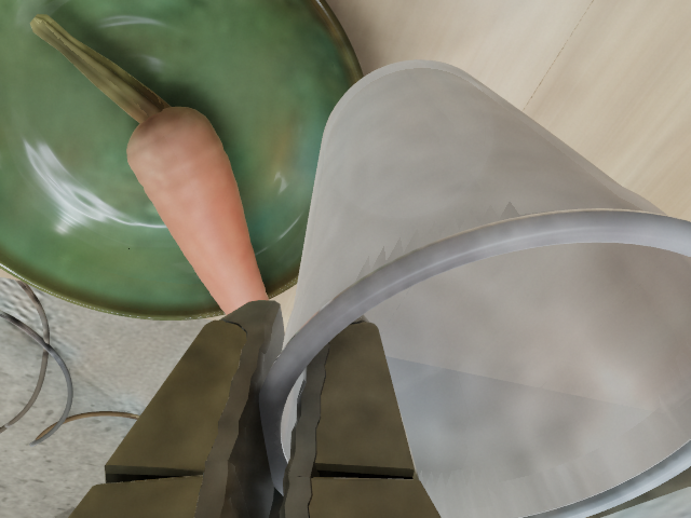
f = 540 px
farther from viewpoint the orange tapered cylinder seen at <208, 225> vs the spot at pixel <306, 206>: the spot at pixel <306, 206>
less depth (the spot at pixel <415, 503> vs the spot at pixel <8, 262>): the spot at pixel <415, 503>
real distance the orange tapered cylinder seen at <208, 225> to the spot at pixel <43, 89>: 9.5 centimetres
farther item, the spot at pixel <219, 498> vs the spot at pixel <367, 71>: the spot at pixel <367, 71>
